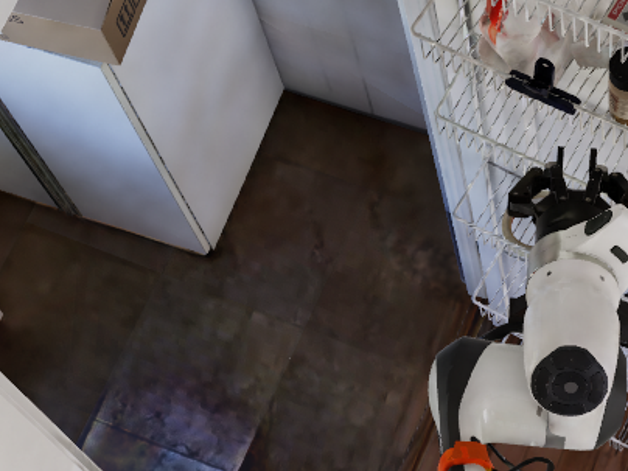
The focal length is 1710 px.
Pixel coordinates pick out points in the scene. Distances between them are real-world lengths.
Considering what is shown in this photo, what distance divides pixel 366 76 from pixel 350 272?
36.9 cm

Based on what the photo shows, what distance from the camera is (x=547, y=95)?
1.820m

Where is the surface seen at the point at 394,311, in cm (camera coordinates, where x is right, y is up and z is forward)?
(14.8, -14.1, 318.6)

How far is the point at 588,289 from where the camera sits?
62.29 inches

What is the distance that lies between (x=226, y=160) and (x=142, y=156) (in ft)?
1.160

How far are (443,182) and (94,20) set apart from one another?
65.5 centimetres

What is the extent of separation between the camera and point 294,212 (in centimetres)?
329.5

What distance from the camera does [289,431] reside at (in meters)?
3.121

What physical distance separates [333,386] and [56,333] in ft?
1.796

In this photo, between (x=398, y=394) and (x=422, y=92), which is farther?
(x=398, y=394)

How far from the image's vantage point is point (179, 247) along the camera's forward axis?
3298 mm

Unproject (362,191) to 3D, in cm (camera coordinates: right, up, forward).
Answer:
(9.4, 8.4, 329.2)

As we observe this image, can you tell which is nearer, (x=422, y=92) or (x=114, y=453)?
(x=422, y=92)

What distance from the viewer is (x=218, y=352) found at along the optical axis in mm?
3201

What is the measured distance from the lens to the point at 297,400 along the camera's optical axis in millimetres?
3143

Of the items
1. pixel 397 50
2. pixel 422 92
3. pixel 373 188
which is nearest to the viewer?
pixel 422 92

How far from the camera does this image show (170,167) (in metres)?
2.962
